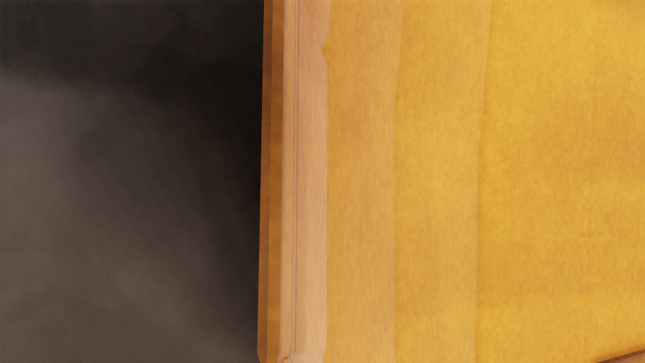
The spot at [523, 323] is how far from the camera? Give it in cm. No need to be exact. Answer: I'd say 37 cm.
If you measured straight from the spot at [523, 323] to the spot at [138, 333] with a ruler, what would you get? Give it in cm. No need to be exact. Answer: Estimated: 19 cm.
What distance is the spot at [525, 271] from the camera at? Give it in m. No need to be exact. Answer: I'd say 0.37 m.
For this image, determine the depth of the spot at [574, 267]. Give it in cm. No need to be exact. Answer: It's roughly 39 cm from the lens.
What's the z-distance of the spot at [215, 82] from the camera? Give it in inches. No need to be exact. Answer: Roughly 12 in from the viewpoint.
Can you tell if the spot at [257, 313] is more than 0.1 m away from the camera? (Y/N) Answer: Y
